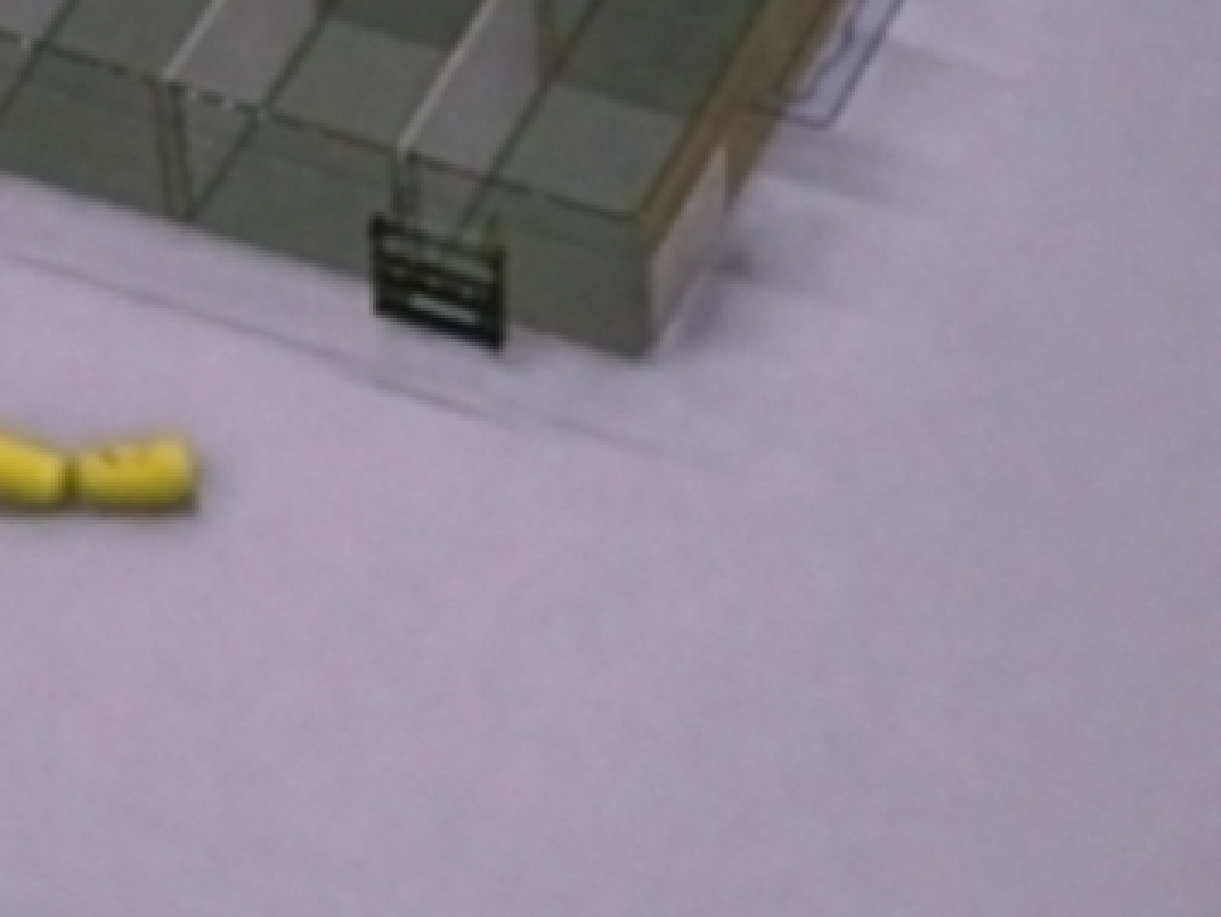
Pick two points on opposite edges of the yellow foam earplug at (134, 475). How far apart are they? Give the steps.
Physical span: about 2.2 cm
Edge pixels: (74, 485), (191, 467)
Span in pixels = sqrt((191 - 74)^2 + (485 - 467)^2) = 118 px
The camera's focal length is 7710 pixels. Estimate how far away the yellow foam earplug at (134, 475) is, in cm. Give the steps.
Depth = focal length * physical span / span in pixels = 7710 * 2.2 / 118 = 143.7 cm
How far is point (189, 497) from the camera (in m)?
1.438
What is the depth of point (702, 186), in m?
1.455
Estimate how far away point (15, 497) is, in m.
1.442
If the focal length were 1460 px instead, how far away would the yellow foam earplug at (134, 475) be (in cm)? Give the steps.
Depth = focal length * physical span / span in pixels = 1460 * 2.2 / 118 = 27.2 cm
